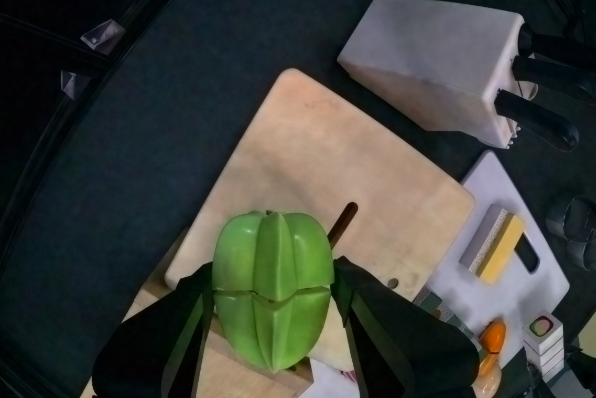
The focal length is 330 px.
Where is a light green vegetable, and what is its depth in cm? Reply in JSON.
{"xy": [295, 253], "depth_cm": 12.9}
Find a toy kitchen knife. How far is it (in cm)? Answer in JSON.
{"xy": [574, 87], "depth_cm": 11.9}
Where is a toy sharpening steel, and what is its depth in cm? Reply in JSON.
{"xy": [564, 52], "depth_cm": 12.2}
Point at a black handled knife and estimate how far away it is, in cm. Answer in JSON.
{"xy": [531, 114], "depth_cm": 13.4}
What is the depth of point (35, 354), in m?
0.340
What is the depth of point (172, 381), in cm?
7.9
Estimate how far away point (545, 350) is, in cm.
23.5
